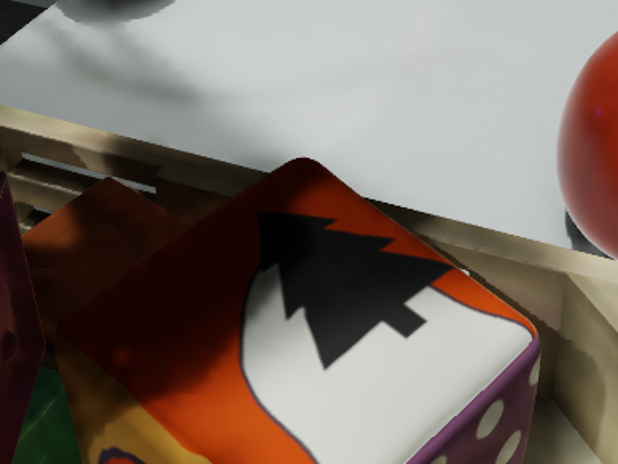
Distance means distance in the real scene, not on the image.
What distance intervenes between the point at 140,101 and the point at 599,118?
0.599 feet

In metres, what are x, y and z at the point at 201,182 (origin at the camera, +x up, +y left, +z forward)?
(0.014, 0.030, 0.386)

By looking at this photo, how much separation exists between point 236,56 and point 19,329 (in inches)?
9.02

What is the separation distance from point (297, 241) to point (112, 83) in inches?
8.99

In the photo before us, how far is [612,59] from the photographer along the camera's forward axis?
40.6 centimetres

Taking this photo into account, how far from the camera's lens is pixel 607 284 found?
1.147 ft

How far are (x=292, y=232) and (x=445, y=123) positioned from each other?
19.1 cm

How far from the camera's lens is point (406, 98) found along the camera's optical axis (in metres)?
0.504

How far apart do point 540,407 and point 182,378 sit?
0.438ft

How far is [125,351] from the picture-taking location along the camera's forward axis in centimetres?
29.1

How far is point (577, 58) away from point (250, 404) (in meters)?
0.281

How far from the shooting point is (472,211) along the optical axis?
1.494ft

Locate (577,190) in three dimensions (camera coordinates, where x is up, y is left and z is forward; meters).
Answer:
(0.012, -0.080, 0.416)

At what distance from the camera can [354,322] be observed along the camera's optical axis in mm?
295

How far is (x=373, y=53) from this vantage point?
1.728 feet

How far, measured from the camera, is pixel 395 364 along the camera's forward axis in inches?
11.32

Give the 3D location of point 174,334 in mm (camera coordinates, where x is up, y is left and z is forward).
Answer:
(-21, 28, 293)

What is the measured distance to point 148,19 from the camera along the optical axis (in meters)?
0.551
